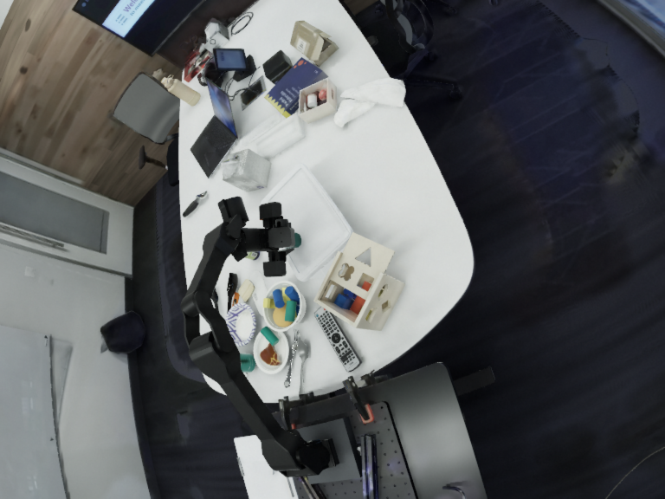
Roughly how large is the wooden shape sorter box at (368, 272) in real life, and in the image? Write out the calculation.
Physical span ~ 19.5 cm
Edge pixels: (345, 321), (382, 246)
Span in pixels = sqrt((382 - 345)**2 + (321 - 246)**2) = 84 px
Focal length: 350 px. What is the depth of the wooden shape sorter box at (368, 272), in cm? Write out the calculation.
Distance from the camera = focal length * physical span / span in pixels = 350 * 19.5 / 84 = 81.2 cm
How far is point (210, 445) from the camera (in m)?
2.104
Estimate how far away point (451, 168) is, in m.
1.687
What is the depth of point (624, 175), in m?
1.174
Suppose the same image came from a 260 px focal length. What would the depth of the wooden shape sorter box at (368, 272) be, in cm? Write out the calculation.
Distance from the camera = focal length * physical span / span in pixels = 260 * 19.5 / 84 = 60.4 cm
